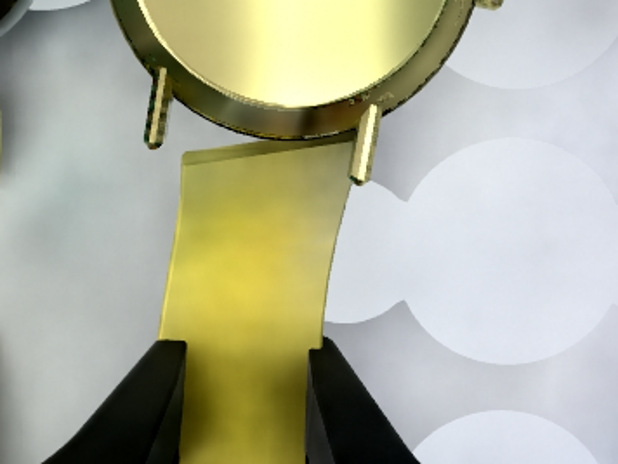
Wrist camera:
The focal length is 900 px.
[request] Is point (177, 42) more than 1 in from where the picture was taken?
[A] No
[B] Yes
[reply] [B] Yes
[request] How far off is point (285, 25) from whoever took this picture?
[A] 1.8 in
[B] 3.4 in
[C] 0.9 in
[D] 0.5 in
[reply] [B] 3.4 in
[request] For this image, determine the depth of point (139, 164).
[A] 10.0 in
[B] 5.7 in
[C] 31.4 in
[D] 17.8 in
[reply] [B] 5.7 in
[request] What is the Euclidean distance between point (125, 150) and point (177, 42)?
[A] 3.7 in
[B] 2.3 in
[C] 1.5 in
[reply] [B] 2.3 in
